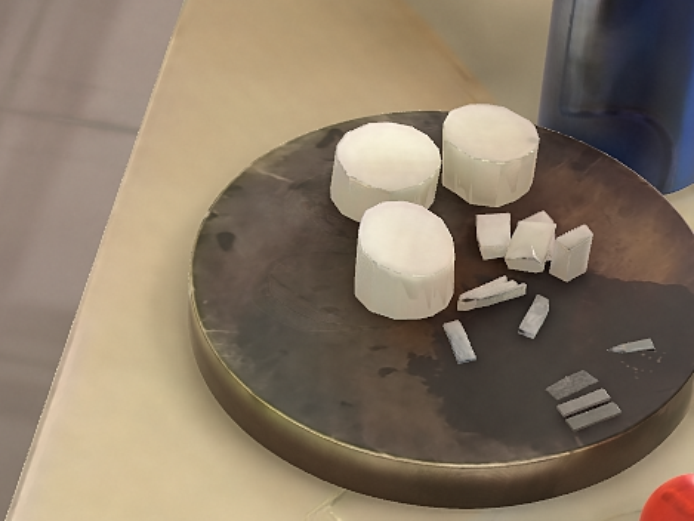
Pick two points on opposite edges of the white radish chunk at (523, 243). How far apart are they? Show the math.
Physical size ≈ 2.3 cm
Endpoints: (510, 240), (547, 250)
Apparent size = √((547 − 510)² + (250 − 240)²) = 38 px
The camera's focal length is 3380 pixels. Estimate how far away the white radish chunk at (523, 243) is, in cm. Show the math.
Distance from the camera = focal length × physical size ÷ apparent size = 3380 × 2.3 ÷ 38 = 204.6 cm
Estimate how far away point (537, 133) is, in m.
2.167
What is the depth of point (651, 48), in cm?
209.9
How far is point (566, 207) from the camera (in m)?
2.113
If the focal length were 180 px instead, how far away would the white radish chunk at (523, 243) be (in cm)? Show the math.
Distance from the camera = focal length × physical size ÷ apparent size = 180 × 2.3 ÷ 38 = 10.9 cm
